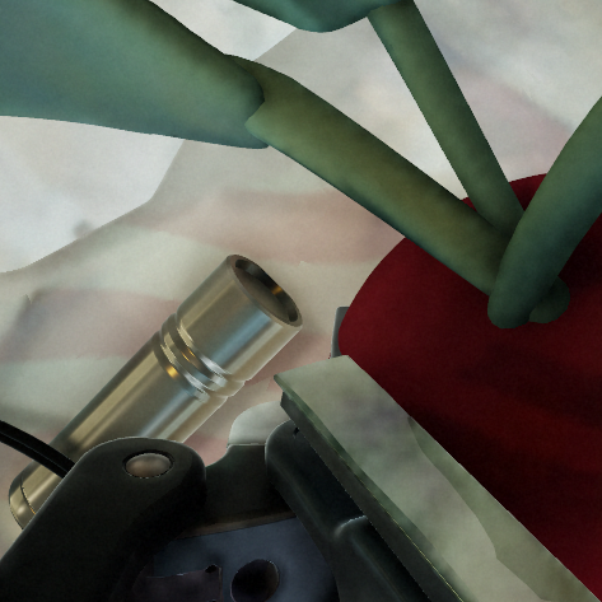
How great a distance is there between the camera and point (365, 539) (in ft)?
0.317

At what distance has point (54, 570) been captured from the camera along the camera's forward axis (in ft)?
0.330

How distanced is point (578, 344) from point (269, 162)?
0.167m

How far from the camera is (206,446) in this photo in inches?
11.72

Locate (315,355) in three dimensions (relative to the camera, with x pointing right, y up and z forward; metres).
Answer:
(0.004, -0.014, 0.287)

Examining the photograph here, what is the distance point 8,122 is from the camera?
0.855ft

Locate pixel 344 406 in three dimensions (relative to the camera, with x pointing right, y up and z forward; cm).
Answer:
(0.5, -1.1, 10.9)

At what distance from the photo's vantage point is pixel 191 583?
119mm

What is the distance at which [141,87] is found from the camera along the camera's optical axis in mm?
137

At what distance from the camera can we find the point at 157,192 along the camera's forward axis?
0.283m

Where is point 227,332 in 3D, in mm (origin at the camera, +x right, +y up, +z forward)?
(-18, -7, 264)

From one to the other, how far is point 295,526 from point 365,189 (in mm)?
41

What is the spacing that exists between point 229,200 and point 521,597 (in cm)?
20.8

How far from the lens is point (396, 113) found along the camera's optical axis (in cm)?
26.7

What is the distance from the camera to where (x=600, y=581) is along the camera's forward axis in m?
0.116
